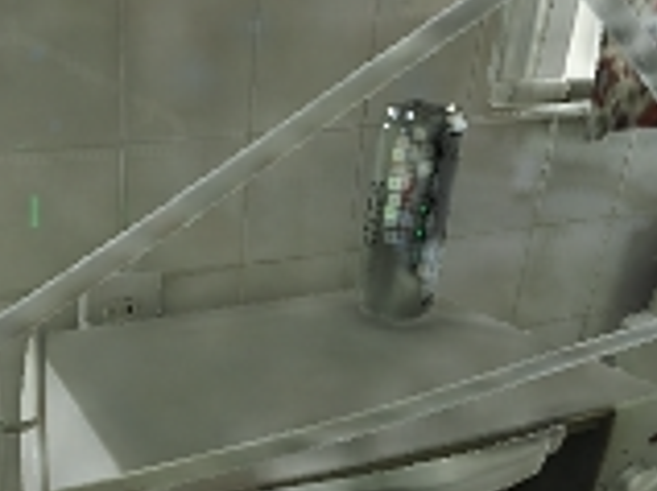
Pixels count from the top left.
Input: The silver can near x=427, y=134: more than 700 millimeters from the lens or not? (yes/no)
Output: No.
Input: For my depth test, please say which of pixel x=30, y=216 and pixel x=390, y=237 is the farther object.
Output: Pixel x=390, y=237 is the farther one.
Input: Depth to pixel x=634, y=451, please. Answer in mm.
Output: Somewhere near 493 millimeters.
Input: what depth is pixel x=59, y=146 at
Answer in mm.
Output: 465 millimeters from the camera.
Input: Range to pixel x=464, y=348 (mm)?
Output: I'd estimate 531 millimeters.
